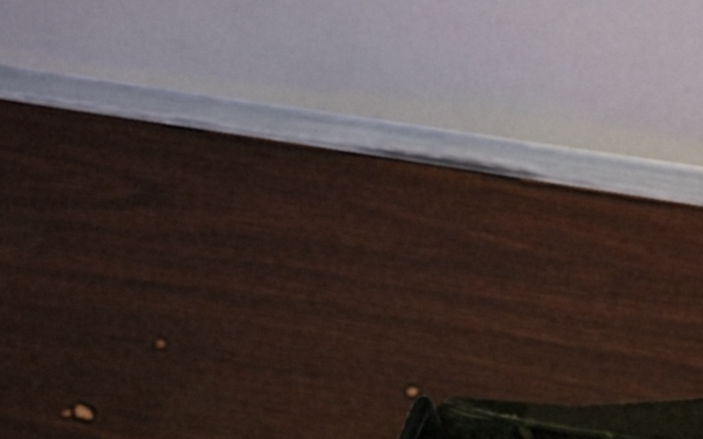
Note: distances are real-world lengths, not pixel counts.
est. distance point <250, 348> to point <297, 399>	3.5 cm
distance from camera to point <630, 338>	85.2 cm
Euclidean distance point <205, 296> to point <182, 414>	6.6 cm
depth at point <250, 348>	85.1 cm
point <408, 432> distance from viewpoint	50.7 cm
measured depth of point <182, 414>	82.7 cm
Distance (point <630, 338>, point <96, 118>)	28.1 cm
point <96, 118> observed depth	95.2 cm
